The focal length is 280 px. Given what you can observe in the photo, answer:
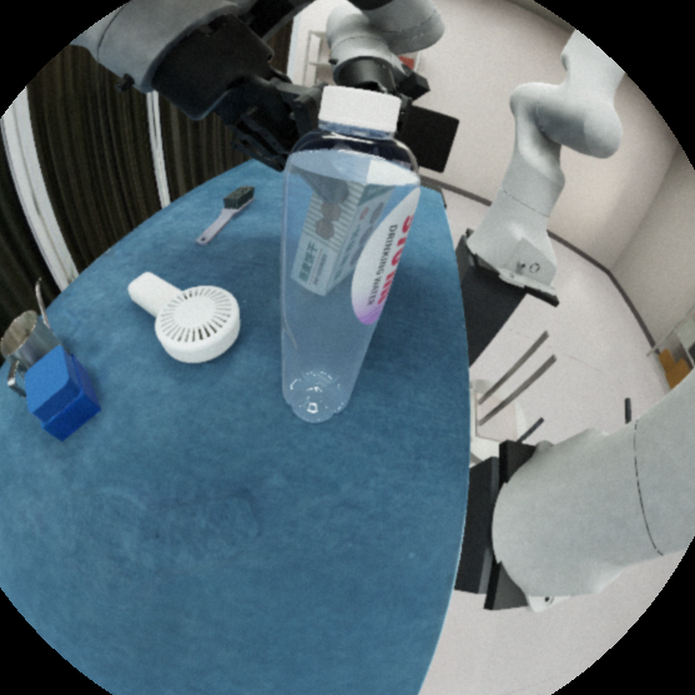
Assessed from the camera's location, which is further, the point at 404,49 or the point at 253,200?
the point at 253,200

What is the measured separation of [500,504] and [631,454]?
131 millimetres

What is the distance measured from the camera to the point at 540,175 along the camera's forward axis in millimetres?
324

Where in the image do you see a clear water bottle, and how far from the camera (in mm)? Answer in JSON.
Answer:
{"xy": [327, 186], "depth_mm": 87}

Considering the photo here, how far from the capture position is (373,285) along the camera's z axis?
0.416ft

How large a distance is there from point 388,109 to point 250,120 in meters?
0.11

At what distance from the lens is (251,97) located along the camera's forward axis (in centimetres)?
11.8

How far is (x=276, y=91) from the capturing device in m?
0.11

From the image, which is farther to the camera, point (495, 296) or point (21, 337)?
point (495, 296)

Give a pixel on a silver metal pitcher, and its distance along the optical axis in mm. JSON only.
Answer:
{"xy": [34, 341], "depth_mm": 153}

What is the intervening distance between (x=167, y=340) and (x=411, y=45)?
0.50m

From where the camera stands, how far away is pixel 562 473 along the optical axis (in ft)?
0.53

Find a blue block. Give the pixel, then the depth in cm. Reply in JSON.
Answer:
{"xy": [50, 378], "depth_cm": 14.8}

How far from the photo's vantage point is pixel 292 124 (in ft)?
0.47

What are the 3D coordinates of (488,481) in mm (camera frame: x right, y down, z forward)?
(143, 132, 235)

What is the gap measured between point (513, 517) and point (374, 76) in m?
0.49

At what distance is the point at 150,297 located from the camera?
0.26 m

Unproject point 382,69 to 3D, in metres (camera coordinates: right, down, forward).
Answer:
(0.051, -0.354, 0.229)

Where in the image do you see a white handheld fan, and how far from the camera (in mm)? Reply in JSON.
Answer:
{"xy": [201, 315], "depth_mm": 249}

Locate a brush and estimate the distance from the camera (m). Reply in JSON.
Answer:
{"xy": [231, 207], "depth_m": 0.450}

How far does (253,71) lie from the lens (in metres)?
0.10

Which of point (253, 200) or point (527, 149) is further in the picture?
point (253, 200)
